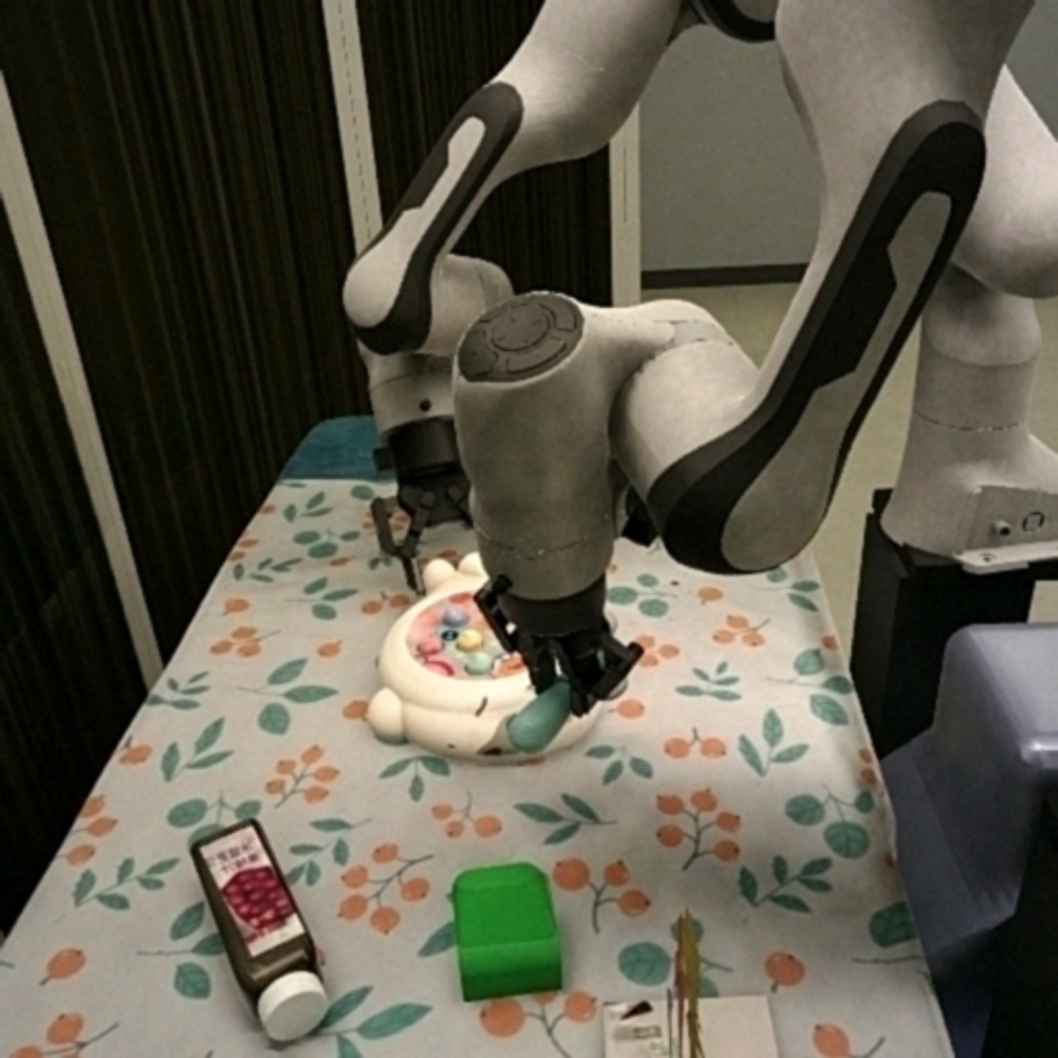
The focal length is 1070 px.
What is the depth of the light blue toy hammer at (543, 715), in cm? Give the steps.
Physical size: about 3.1 cm
Edge pixels: (530, 702), (559, 732)
Apparent size = sqrt((559 - 530)^2 + (732 - 702)^2) = 42 px
Depth = focal length * physical size / apparent size = 1070 * 3.1 / 42 = 79.0 cm
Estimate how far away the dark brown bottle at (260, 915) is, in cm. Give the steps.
Physical size: about 5.2 cm
Edge pixels: (219, 933), (295, 902)
Apparent size = sqrt((295 - 219)^2 + (933 - 902)^2) = 82 px
Depth = focal length * physical size / apparent size = 1070 * 5.2 / 82 = 67.9 cm
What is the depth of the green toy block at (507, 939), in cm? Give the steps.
Physical size: about 8.1 cm
Edge pixels: (498, 866), (514, 995)
Apparent size = sqrt((514 - 498)^2 + (995 - 866)^2) = 130 px
Depth = focal length * physical size / apparent size = 1070 * 8.1 / 130 = 66.7 cm
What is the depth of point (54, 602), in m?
1.464
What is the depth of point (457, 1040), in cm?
67.0
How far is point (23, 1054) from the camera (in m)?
0.678
